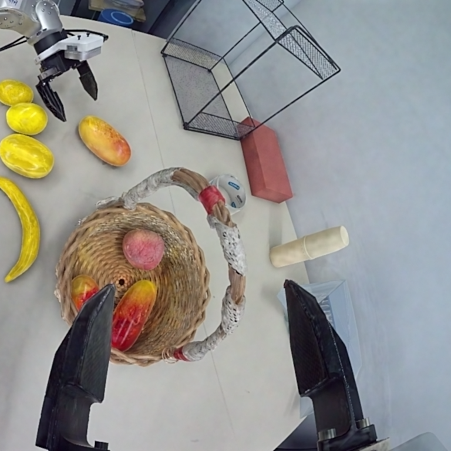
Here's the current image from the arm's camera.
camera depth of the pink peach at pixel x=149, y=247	13.5 inches.
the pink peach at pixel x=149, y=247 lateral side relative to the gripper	Left.
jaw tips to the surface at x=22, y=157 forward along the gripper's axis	8.8 inches.
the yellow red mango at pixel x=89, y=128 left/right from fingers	6.7 inches to the left.
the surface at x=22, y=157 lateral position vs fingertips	9.6 inches to the left.
